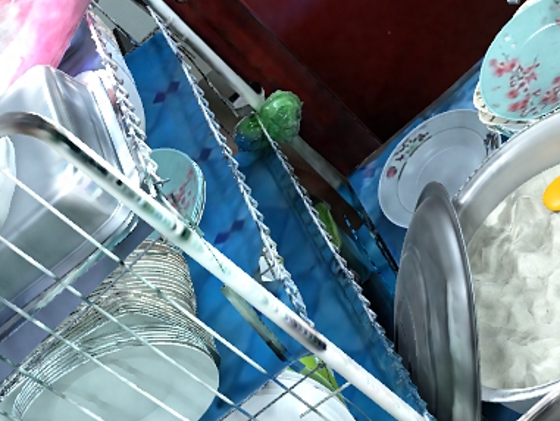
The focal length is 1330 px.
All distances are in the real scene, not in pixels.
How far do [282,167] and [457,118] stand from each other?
0.304 m

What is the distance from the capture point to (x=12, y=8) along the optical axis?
4.820ft

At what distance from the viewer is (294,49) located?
241.5cm

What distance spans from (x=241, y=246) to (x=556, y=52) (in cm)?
66.3

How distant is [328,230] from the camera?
2253 millimetres

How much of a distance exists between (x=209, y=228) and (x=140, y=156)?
1.356 ft

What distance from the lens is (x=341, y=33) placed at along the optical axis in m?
2.424

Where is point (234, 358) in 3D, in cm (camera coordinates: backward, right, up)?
(-154.5, -5.3, -17.2)

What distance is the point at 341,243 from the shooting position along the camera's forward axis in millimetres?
2213

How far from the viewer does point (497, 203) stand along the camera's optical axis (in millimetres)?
1889

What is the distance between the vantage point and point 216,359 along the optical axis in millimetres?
1520

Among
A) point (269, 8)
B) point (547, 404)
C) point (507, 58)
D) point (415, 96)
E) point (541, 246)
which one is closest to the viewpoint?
point (547, 404)

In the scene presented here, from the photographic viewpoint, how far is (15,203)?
50.77 inches

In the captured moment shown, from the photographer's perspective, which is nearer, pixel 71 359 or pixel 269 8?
pixel 71 359

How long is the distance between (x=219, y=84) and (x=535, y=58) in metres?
1.741

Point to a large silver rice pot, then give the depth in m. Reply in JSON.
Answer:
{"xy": [541, 143], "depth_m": 1.834}

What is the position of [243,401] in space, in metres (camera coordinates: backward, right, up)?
(-1.437, -0.040, -0.206)

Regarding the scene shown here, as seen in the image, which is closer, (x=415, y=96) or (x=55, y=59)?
(x=55, y=59)
